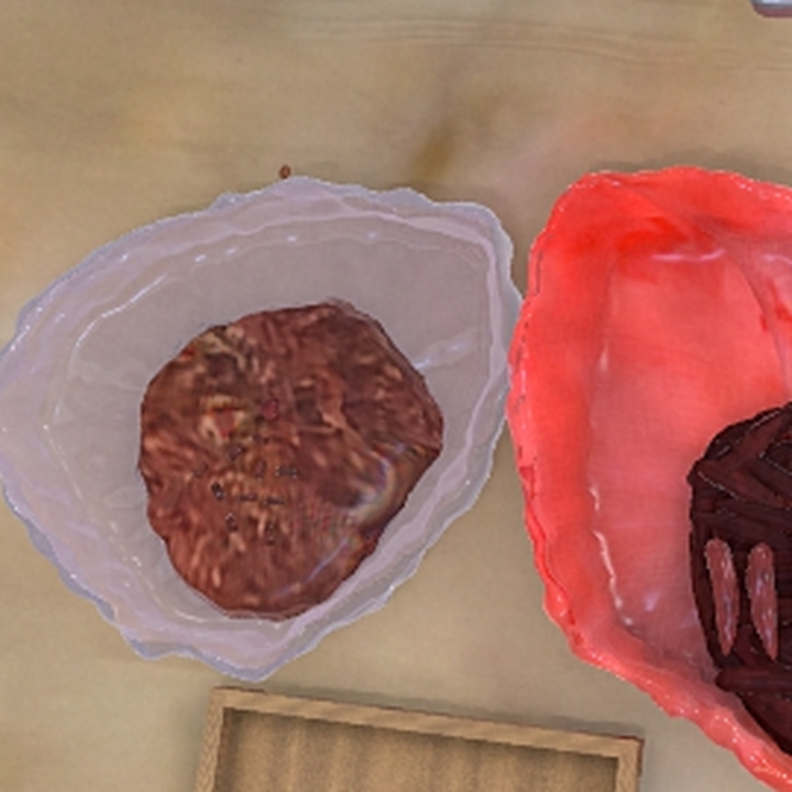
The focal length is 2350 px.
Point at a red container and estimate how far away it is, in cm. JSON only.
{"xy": [646, 303], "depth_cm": 111.3}
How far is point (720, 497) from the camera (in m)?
1.074
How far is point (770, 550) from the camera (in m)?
1.053
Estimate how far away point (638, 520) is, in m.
1.092
